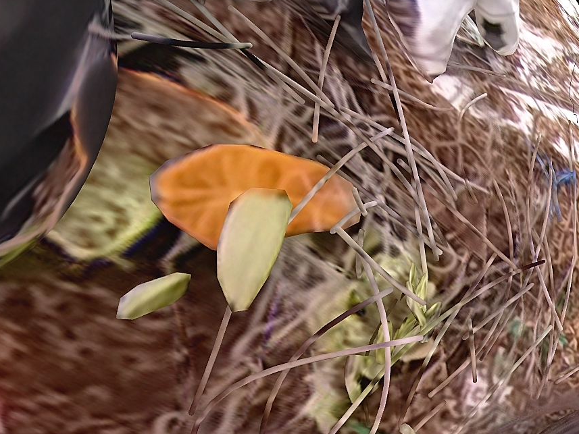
- the surface at 253,227 range from camera (millimetres): 171
- the surface at 80,30 range from camera (millimetres): 146
- the surface at 561,329 range from camera (millimetres): 246
- the surface at 180,10 range from camera (millimetres): 214
